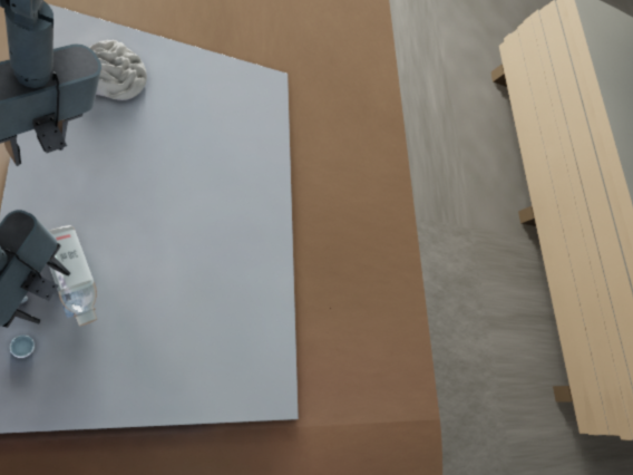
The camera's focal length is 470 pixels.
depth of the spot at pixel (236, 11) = 1.32m.
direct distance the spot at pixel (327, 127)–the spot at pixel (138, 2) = 0.58m.
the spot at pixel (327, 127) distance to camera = 1.35m.
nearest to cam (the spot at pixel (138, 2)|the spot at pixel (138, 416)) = The spot at pixel (138, 416).
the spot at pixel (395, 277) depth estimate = 1.31m.
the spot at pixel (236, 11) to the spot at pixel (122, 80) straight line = 0.46m.
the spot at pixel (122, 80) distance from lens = 1.03m.
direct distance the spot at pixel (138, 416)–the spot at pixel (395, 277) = 0.73m.
